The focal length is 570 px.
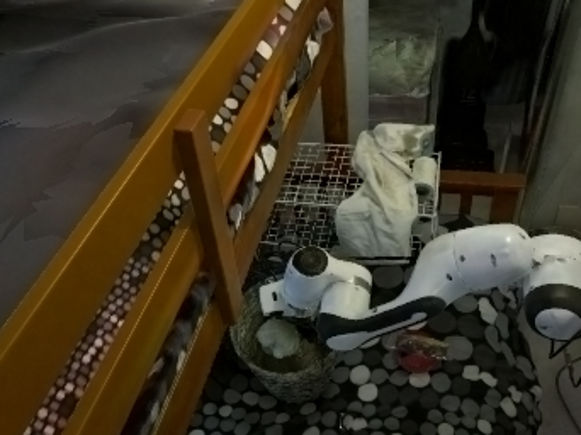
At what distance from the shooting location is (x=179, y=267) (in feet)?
2.372

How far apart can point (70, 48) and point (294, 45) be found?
1.525 ft

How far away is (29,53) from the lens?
114.1cm

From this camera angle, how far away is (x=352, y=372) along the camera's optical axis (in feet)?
5.119

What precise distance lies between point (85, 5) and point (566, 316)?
3.978ft

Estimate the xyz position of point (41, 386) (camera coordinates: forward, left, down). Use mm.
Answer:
(477, 210, 142)

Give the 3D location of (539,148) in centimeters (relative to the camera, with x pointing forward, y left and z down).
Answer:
(262.2, -113.4, -31.8)

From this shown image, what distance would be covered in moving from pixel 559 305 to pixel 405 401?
69.3cm

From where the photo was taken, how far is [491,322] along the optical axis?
1699 mm

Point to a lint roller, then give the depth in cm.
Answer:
(422, 175), 151.1 cm

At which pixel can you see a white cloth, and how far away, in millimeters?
(393, 213), 1485 millimeters

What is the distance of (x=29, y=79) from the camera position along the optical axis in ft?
3.432

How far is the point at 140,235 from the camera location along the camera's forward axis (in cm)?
61.5

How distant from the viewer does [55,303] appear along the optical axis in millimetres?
483

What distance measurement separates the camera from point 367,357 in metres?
1.591
